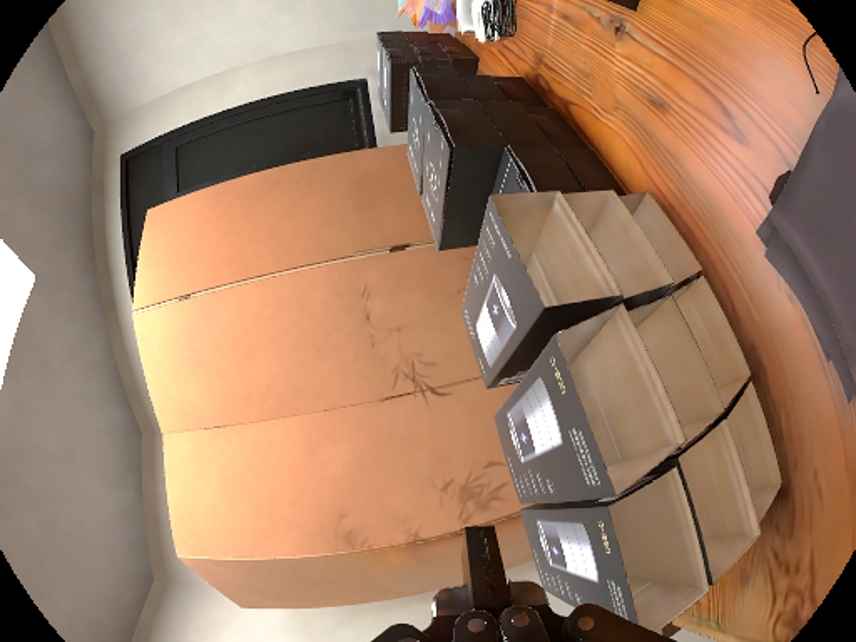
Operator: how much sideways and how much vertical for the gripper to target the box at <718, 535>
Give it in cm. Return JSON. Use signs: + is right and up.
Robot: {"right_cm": 21.8, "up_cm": -9.9}
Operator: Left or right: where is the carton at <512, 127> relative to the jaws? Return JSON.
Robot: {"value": "right"}
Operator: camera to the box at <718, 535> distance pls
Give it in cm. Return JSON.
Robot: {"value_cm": 15.8}
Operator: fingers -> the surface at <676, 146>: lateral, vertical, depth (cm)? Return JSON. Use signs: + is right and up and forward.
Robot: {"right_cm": 20.6, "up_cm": 21.6, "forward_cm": 15.5}
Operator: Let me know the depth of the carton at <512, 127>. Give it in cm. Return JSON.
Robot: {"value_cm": 32.7}
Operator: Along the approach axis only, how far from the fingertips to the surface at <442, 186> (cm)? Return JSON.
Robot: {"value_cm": 29.2}
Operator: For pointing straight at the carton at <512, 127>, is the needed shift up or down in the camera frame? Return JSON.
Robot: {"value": "up"}
